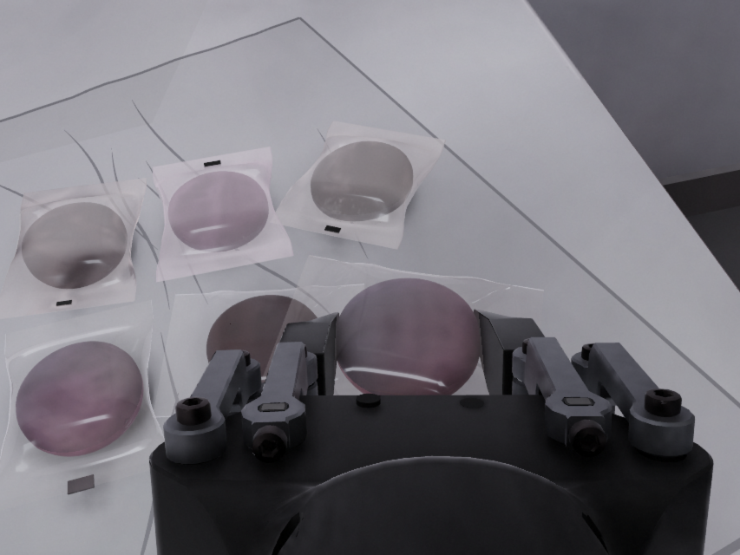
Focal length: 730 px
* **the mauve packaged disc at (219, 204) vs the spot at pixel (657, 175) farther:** The spot at pixel (657, 175)
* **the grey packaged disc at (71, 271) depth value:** 0.311 metres
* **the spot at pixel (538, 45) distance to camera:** 0.449 metres
